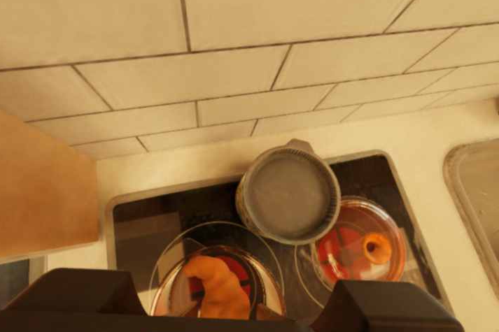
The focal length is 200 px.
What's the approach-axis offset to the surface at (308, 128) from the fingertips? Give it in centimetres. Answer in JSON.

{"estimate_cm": 11.1}

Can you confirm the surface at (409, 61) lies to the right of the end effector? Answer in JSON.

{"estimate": true}

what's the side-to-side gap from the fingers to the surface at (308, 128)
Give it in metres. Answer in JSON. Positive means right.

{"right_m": 0.082}

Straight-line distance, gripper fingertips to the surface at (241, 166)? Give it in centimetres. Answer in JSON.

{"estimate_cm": 11.5}

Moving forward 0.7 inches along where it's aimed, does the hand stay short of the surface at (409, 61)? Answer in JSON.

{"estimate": true}

